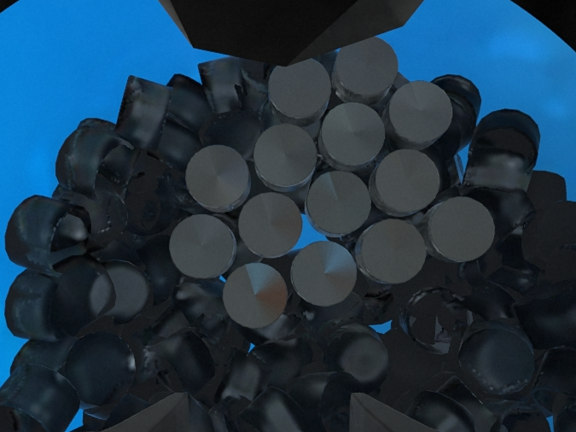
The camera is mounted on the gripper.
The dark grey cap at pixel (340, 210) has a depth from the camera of 0.246 m.
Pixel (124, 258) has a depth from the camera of 0.259 m.
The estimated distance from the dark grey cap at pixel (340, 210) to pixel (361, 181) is 0.015 m.
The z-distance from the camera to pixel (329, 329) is 0.268 m.
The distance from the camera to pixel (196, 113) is 0.267 m.
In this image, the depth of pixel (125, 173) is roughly 0.247 m.
